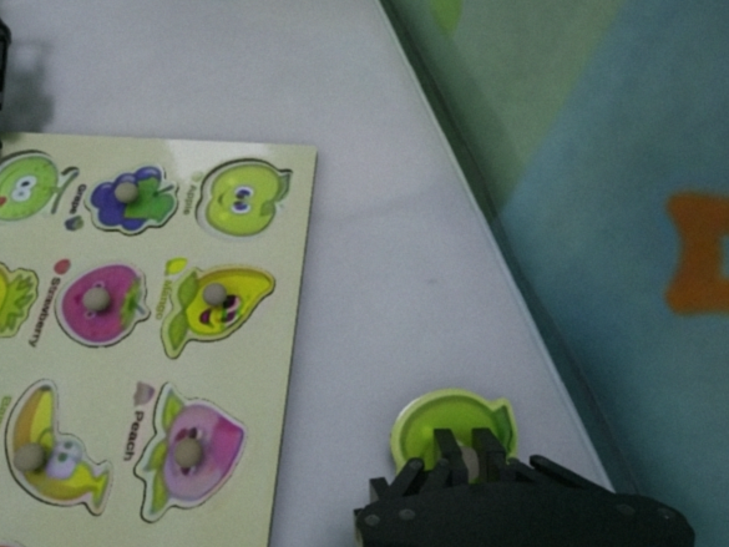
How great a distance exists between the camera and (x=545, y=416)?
225 mm

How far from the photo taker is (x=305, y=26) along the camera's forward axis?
32.5 cm

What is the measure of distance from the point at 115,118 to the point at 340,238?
18.3 centimetres

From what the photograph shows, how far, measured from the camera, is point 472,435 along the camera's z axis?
0.183 metres

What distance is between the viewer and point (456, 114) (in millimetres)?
312

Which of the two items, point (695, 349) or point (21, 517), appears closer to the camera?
point (695, 349)

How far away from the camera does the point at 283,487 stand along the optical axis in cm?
21.3

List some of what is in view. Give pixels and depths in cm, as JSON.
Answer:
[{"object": "fruit puzzle board", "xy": [31, 223], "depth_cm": 25.7}]

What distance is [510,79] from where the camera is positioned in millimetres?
240

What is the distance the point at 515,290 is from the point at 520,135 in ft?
0.289

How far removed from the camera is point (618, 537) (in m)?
0.111

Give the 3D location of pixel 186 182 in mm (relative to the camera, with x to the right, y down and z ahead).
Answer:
(-111, -57, 267)

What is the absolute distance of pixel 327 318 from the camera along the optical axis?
24.4 centimetres

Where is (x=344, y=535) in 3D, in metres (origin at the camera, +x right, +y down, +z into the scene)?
(-0.010, 0.123, 0.206)

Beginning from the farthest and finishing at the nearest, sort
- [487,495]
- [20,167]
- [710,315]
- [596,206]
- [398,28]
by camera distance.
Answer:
[398,28], [20,167], [596,206], [710,315], [487,495]

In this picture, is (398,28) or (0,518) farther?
(398,28)

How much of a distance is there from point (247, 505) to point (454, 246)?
174mm

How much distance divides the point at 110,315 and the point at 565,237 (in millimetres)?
244
